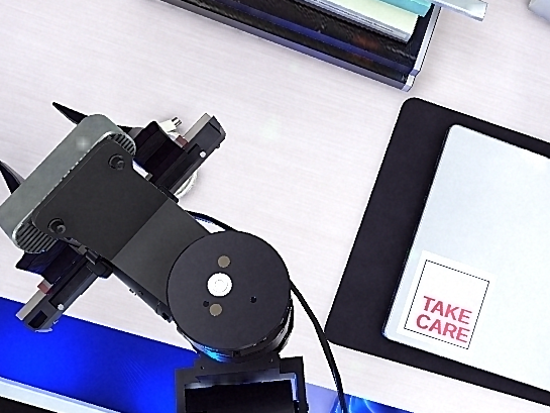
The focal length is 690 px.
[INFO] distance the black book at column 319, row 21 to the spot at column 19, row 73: 295 mm
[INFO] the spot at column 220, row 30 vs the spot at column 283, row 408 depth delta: 328 mm
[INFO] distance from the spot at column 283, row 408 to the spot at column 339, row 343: 309 mm
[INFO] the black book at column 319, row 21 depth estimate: 668 mm
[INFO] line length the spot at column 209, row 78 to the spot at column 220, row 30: 50 mm
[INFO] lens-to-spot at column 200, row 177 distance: 703 mm
